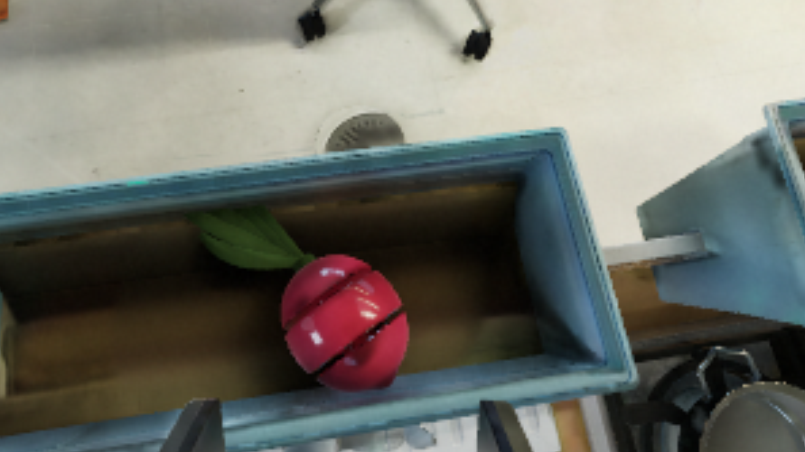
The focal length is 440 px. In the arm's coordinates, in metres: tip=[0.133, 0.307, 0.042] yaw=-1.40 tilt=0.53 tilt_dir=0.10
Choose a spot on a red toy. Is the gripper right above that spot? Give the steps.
Red toy: pixel (323, 320)
Where the gripper would land: (350, 391)
Gap right in the picture ≈ -0.011 m
Gap up in the picture ≈ 0.026 m
Picture right, in the arm's axes = (cos(yaw), sin(yaw)) = (cos(-1.40), sin(-1.40)) = (0.170, -0.985)
Picture up, in the arm's axes = (-sin(yaw), cos(yaw)) = (0.985, 0.170)
Move = gap right * picture right + gap up * picture up = -0.011 * (0.170, -0.985) + 0.026 * (0.985, 0.170) = (0.024, 0.015) m
New position = tip + move = (0.133, 0.307) + (0.024, 0.015) = (0.157, 0.322) m
Length of the move = sqrt(0.024^2 + 0.015^2) = 0.028 m
Lined up (within 0.02 m)? 0.028 >= 0.02, so no
